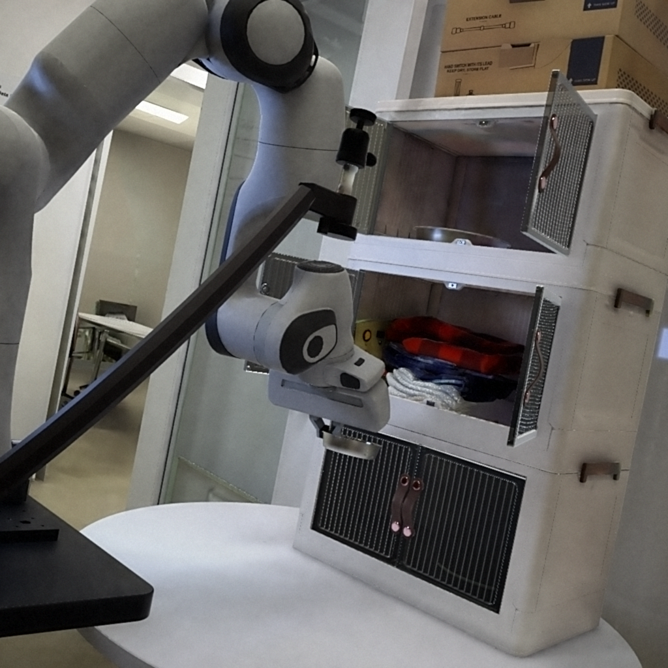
Prompt: Which is farther away in this picture, the round metal container seen at column 349, row 442 or the red cloth seen at column 404, row 327?
Response: The red cloth

Prompt: How far into the scene is the blue cloth seen at column 480, row 393, counting from the camera? In meters, please.
Response: Approximately 1.4 m

Prompt: Which has the larger distance to the camera, the surface at column 664, row 355 or the surface at column 299, row 607?
Response: The surface at column 664, row 355

Prompt: What distance is the surface at column 508, row 16 from the camera at? In meters, please.
Response: Approximately 1.3 m

Prompt: Is the surface at column 626, row 308 less than 3 m from the camera?
Response: Yes

Prompt: So how far away from us is the surface at column 361, row 242 in this picture? In meters, please.
Response: Approximately 1.4 m

